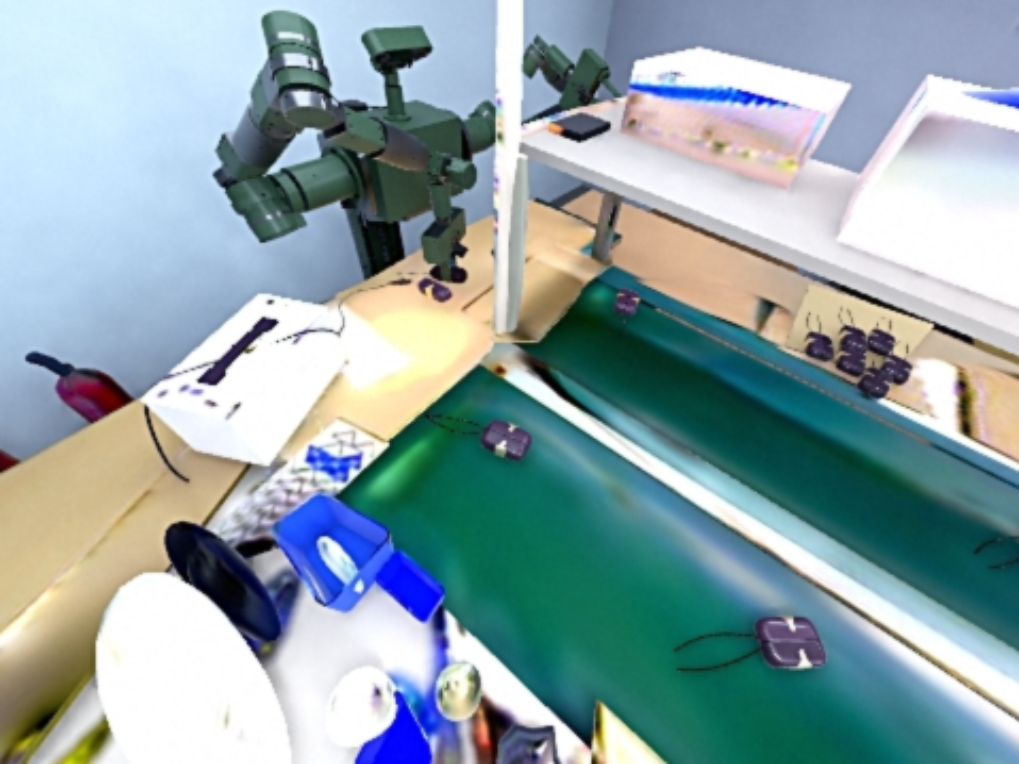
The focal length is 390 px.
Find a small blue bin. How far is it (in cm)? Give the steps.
Position in the image: (396, 573)
Endpoints: (385, 563), (436, 608)
Span in the image = sqrt((436 - 385)^2 + (608 - 563)^2) = 68 px
Physical span ≈ 10.6 cm
Depth = focal length * physical span / span in the image = 390 * 10.6 / 68 = 60.8 cm
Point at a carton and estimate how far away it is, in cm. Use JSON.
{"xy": [754, 96], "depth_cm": 63.5}
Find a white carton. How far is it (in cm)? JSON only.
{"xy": [949, 209], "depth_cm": 48.2}
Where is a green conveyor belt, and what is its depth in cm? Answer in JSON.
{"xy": [930, 522], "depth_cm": 83.1}
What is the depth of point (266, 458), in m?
0.679
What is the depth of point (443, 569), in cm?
66.8
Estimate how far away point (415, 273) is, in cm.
109.5
